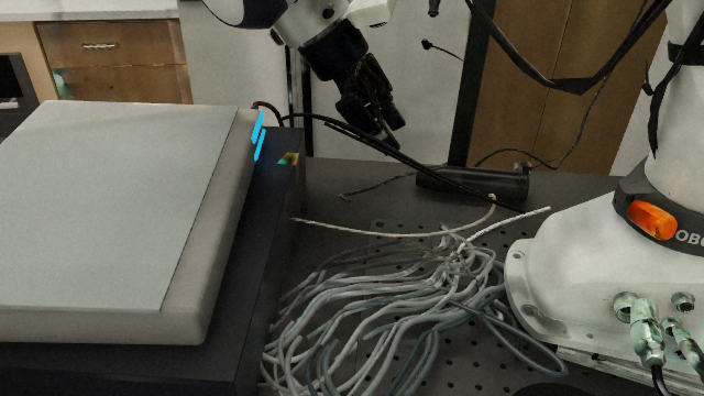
Tell me how far it is between the point at (139, 314) and the point at (652, 301). I need it in m.
Answer:
0.417 m or so.
How much distance separates the camera from the point at (68, 272)? I need it in m.
Answer:
About 0.454 m from the camera.
Which one is less deep in the scene, the point at (139, 314) or the point at (549, 330)?
Answer:
The nearer one is the point at (139, 314).
If you measured straight from the point at (325, 146) to the point at (534, 37) with a ruler, what would you get? I need it in m.
Answer:
I get 0.778 m.
What's the depth to the point at (548, 292)? I need it in m.
Answer:
Its depth is about 0.527 m.
Measure how much further back the point at (325, 146) is relative to the point at (652, 301). I need it in m.
Answer:
Looks like 1.411 m.
